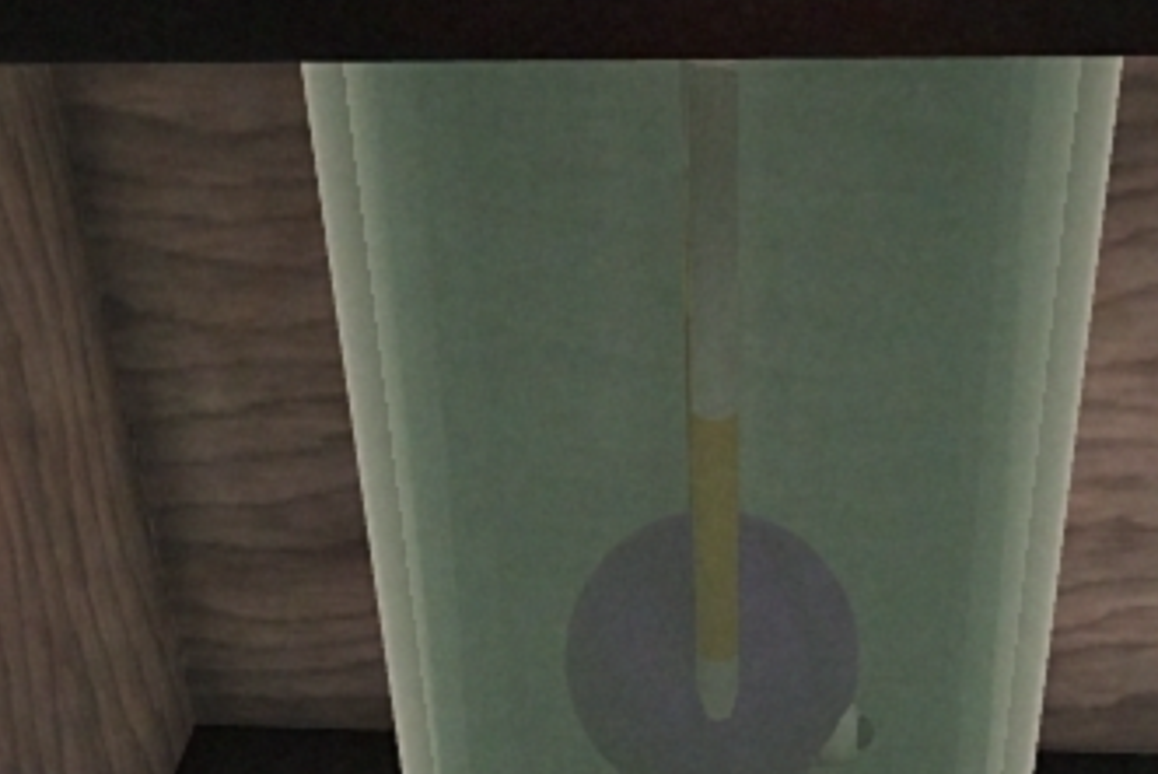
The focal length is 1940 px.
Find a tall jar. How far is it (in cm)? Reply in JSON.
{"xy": [676, 726], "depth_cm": 12.8}
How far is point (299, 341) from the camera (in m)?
0.184
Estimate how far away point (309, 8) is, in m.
0.017
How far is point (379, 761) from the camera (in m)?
0.209
